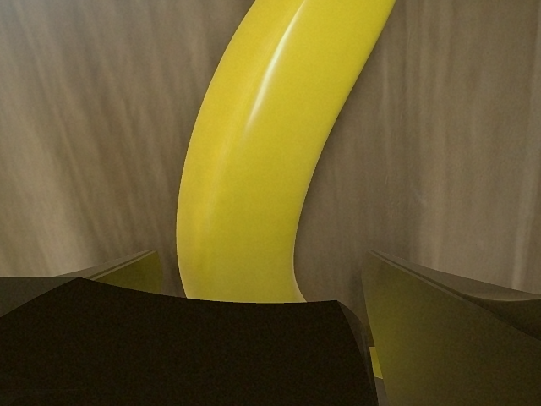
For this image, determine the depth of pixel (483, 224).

approx. 19.4 centimetres

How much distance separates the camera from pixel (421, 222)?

approx. 18.5 centimetres

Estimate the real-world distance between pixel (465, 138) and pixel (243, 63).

approx. 9.7 centimetres

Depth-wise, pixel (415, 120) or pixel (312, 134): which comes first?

pixel (312, 134)

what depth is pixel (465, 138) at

approx. 17.5 centimetres

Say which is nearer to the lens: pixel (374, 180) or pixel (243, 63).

pixel (243, 63)

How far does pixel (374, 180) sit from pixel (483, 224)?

approx. 5.5 centimetres

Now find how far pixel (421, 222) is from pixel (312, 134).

approx. 8.3 centimetres

